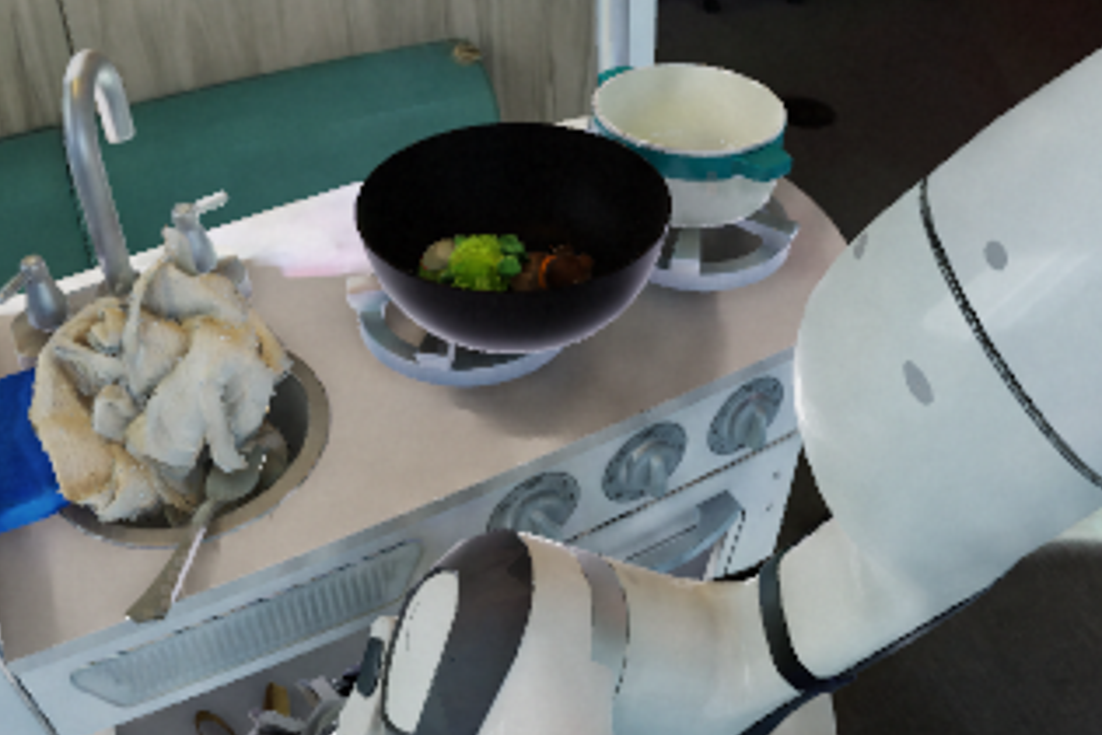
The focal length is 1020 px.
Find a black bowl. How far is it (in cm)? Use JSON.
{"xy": [470, 190], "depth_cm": 62.0}
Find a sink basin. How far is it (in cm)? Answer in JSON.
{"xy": [302, 421], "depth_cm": 58.3}
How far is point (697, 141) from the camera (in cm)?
69.6
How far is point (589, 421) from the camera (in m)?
0.54
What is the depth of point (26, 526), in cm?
50.3
